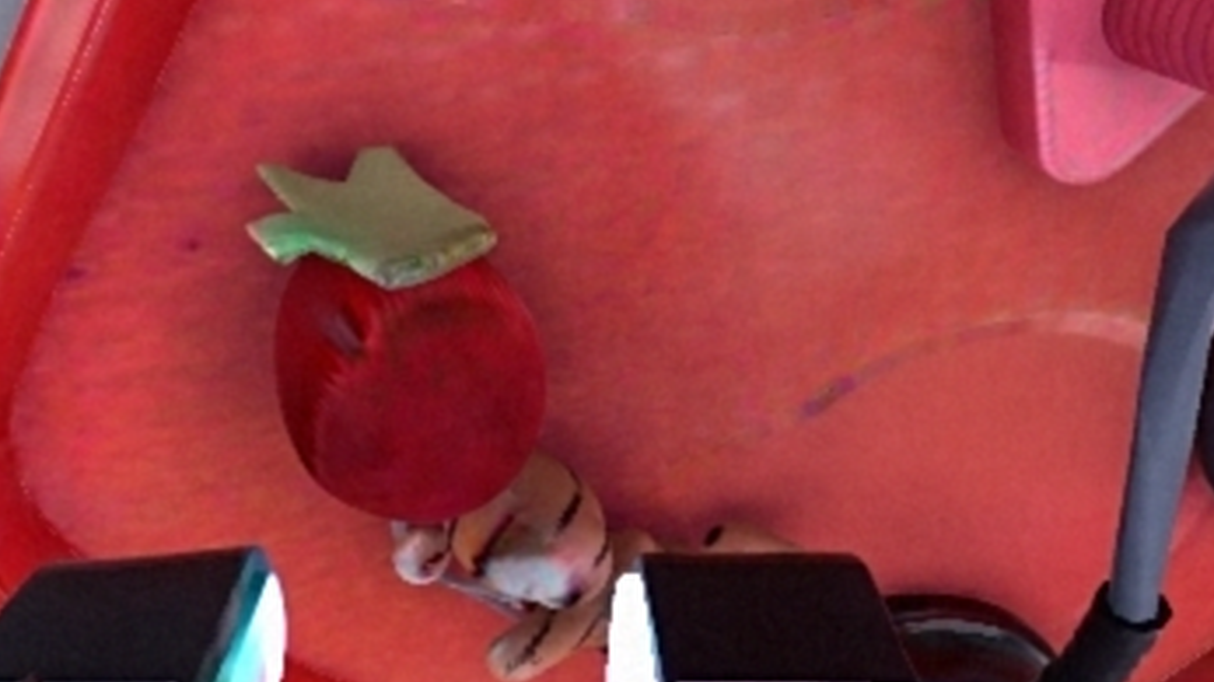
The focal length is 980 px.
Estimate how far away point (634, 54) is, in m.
0.16
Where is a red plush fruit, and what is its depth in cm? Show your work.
Position in the image: (393, 421)
Edges: (369, 147), (437, 520)
Size in pixels = √((437 − 369)² + (520 − 147)²) = 379 px
Real size ≈ 6.0 cm
Depth = focal length × real size / size in pixels = 980 × 6.0 / 379 = 15.5 cm
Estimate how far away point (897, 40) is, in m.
0.16
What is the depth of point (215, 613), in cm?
10.5
